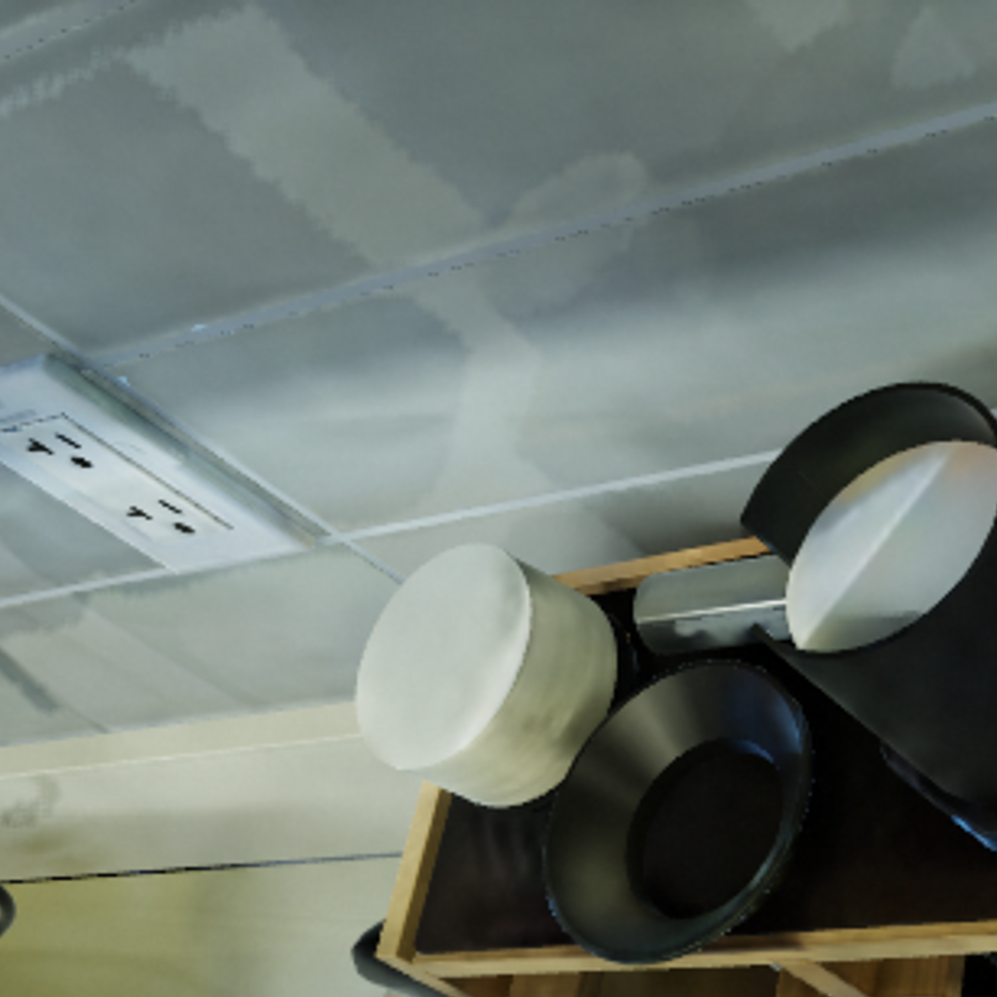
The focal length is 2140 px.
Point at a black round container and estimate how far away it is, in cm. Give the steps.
Pixel: (670, 725)
Edge pixels: (565, 930), (795, 699)
Size in the image = √((795 - 565)² + (930 - 699)²) = 326 px
True size ≈ 8.0 cm
Distance from the camera = focal length × true size / size in the image = 2140 × 8.0 / 326 = 52.5 cm
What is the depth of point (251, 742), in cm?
82.2
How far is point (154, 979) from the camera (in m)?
0.952
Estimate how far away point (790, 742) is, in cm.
51.7
